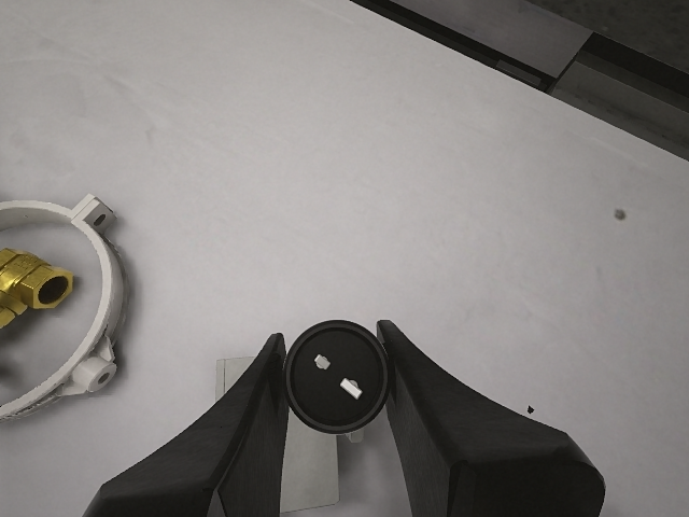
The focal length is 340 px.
How far does the white pipe clamp near 108,324 sit from the black cylinder near 341,366?
(1) 4 cm (2) 8 cm (3) 16 cm (4) 2 cm
3
Tell me the distance from the camera to the white pipe clamp near 108,324.
(1) 32 cm (2) 96 cm (3) 19 cm (4) 56 cm
3
For this image, determine the depth of the point at 411,26.
(1) 34 cm (2) 55 cm
1
I want to know how far the black cylinder near 341,366 is from the camera.
(1) 18 cm (2) 67 cm (3) 35 cm (4) 9 cm
4
